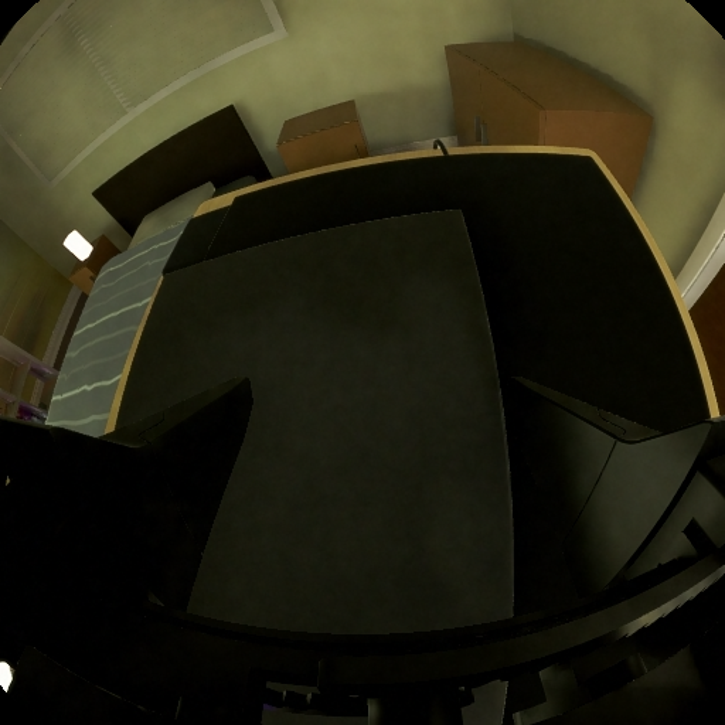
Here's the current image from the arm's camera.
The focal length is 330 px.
Pixel x=435, y=289: how much farther than pixel x=367, y=526?
=> 4.0 centimeters
In this image, is pixel x=545, y=545 over 6.2 centimeters away from the camera? Return a boolean.
=> True
If I'm looking through this camera, how far away is pixel x=138, y=506?
=> 5.0 centimeters
What is the Euclidean distance between pixel x=138, y=506 and pixel x=378, y=690?
=> 5.3 centimeters
Which one is more distant from the lens: pixel x=378, y=690 or pixel x=364, y=473?
=> Pixel x=364, y=473
How far away does pixel x=425, y=357 sit from the point where this was shot?
=> 14.3 centimeters
Pixel x=425, y=357 to pixel x=545, y=545, how far?
=> 10.0 centimeters
